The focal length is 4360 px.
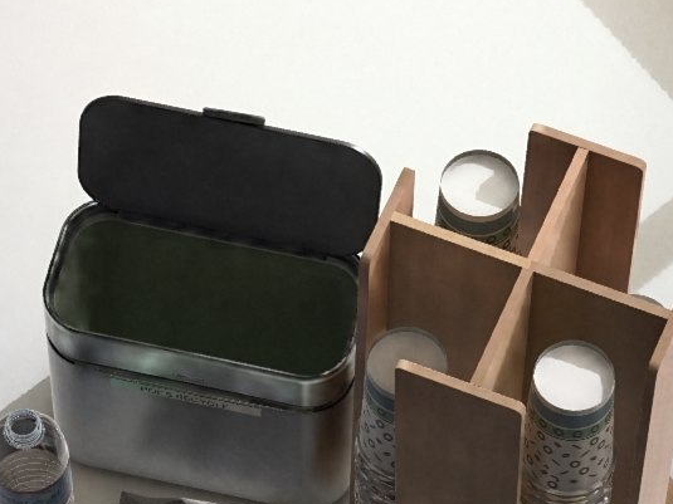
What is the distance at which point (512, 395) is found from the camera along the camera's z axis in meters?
3.179

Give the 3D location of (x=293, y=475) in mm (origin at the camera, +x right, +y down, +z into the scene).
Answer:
(-34, 176, 3439)

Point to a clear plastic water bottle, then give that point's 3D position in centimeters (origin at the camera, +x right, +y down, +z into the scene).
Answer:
(19,446), at (-24.1, 14.8, 331.2)

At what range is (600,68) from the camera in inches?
146.03

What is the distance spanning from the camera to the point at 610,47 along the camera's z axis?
372.0 cm

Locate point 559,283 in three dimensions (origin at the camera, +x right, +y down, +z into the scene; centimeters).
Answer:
(15.6, 2.2, 306.7)

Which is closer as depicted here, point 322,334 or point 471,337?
point 471,337

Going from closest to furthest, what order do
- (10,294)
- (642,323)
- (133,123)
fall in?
1. (642,323)
2. (133,123)
3. (10,294)

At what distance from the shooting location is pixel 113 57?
3710 mm

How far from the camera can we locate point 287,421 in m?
3.364

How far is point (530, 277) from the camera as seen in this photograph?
306.5 centimetres

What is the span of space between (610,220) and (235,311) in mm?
399

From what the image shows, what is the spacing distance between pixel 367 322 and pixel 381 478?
5.05 inches

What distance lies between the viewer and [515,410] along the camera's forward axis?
9.875 feet

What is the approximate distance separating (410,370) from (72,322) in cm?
48.5

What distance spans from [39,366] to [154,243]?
206 millimetres

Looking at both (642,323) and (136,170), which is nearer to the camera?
(642,323)

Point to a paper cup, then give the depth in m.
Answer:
(561, 439), 3.071 m

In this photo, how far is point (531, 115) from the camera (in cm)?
368.5
